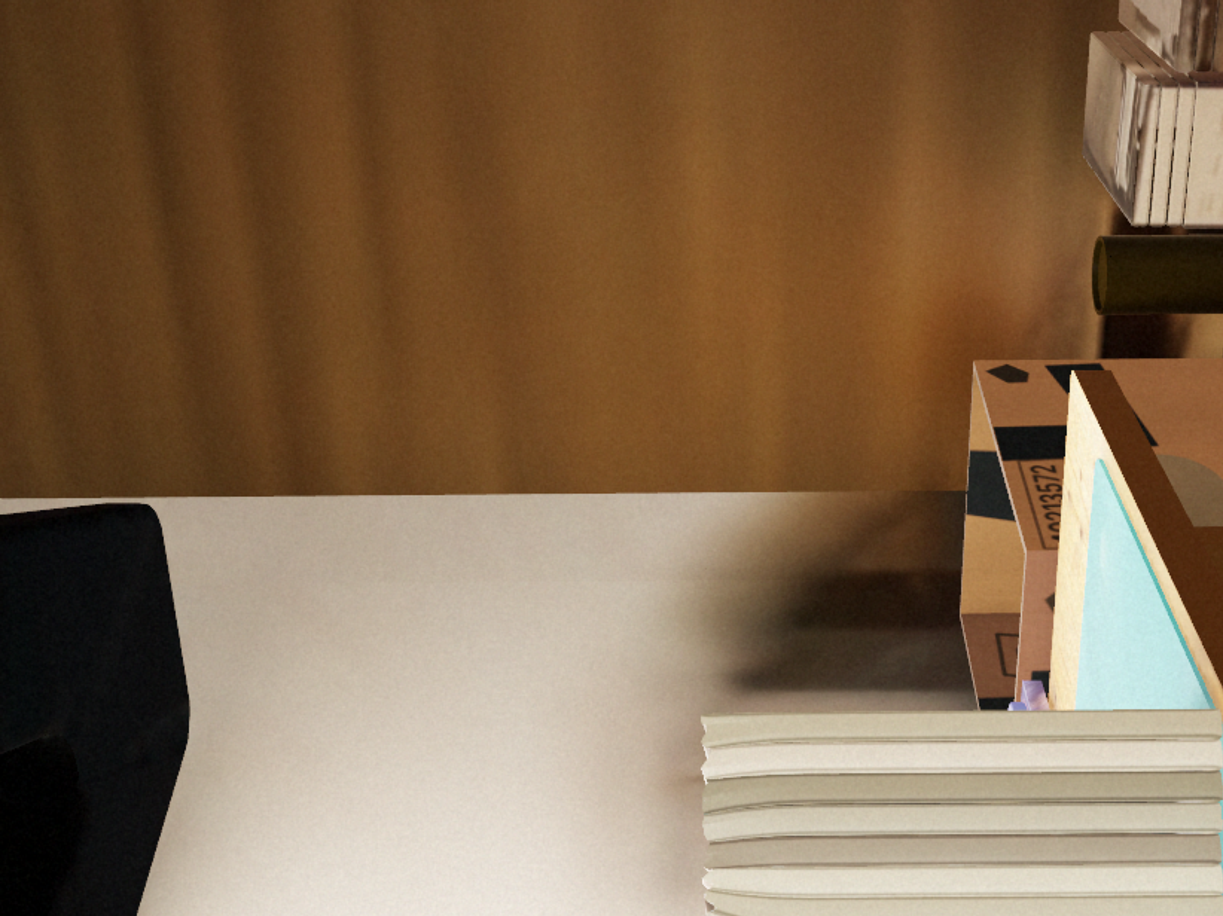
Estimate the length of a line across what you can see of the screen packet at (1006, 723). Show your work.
Physical size ≈ 16.3 cm
Edges: (703, 735), (1221, 716)
Apparent size = √((1221 - 703)² + (735 - 716)²) = 518 px
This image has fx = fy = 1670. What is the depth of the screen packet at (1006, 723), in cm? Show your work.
Distance = focal length · physical size / apparent size = 1670 · 16.3 / 518 = 52.6 cm
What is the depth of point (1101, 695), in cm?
72.0
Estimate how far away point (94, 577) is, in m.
0.08
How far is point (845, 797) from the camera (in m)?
0.53
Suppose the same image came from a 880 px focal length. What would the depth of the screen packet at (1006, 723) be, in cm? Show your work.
Distance = focal length · physical size / apparent size = 880 · 16.3 / 518 = 27.7 cm
